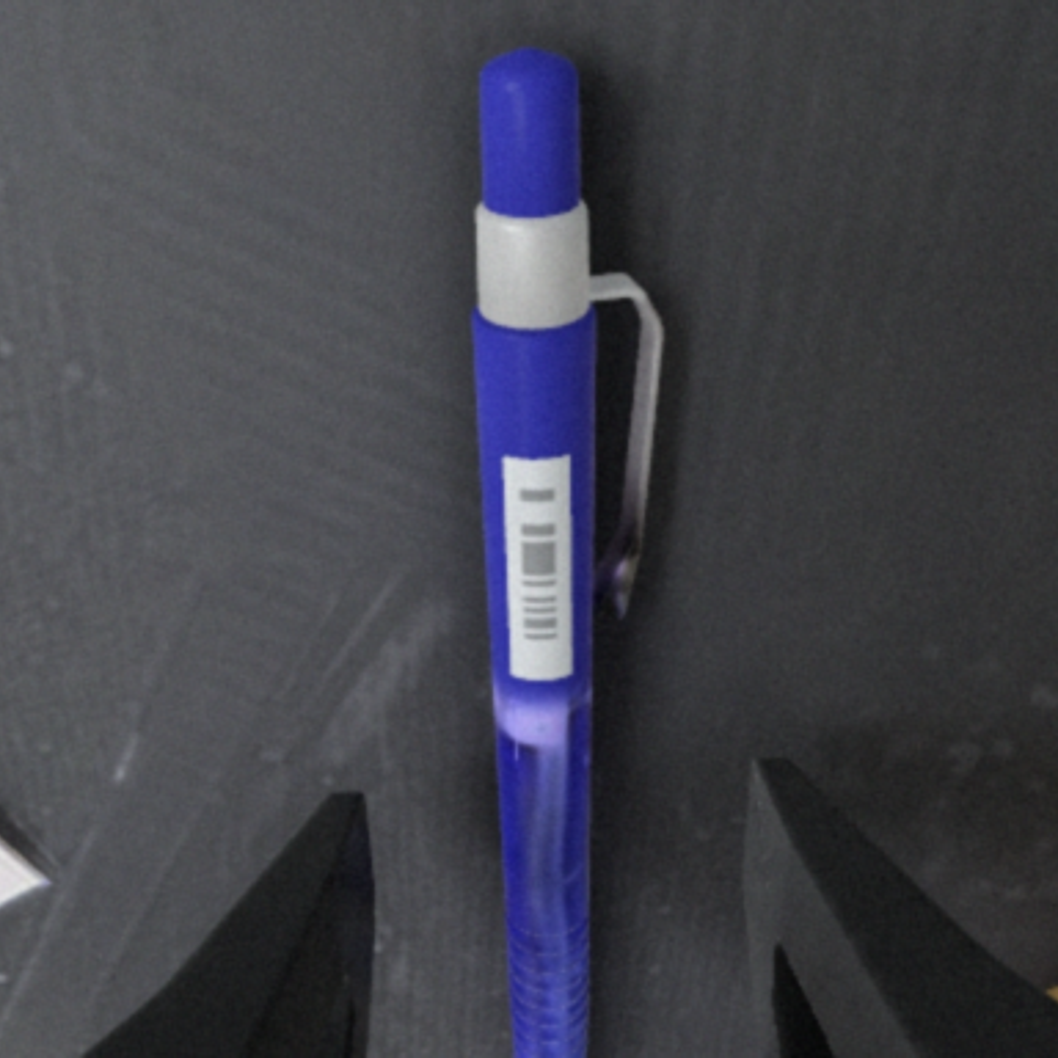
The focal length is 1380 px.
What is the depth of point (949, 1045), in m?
0.07
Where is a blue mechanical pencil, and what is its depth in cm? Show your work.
Position in the image: (549, 872)
Endpoints: (485, 556), (641, 547)
Size in pixels = sqrt((641 - 485)^2 + (556 - 547)^2) = 156 px
Actual size ≈ 1.3 cm
Depth = focal length * actual size / size in pixels = 1380 * 1.3 / 156 = 11.5 cm
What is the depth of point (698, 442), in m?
0.11
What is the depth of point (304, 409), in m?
0.11
